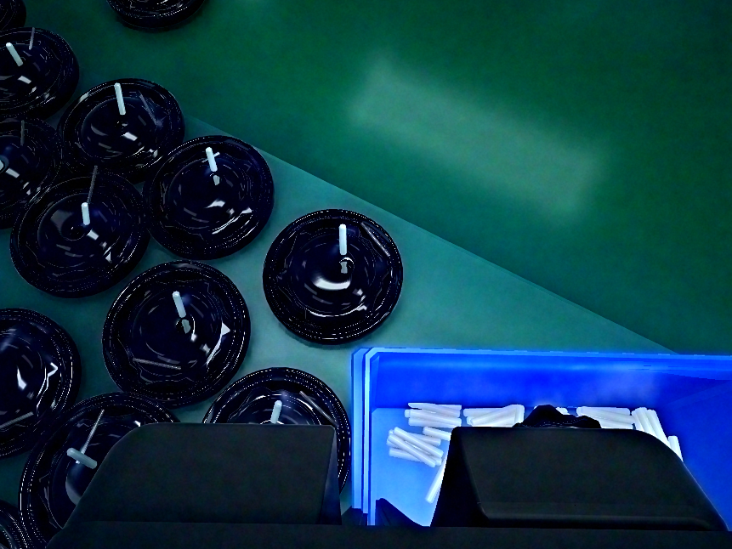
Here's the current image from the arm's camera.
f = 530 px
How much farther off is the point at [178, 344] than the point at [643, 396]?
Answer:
About 34mm.
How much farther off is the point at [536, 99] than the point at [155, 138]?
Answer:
About 53mm.
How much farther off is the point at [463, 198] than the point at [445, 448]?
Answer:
About 93mm.
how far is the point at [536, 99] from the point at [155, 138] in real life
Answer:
About 214mm.
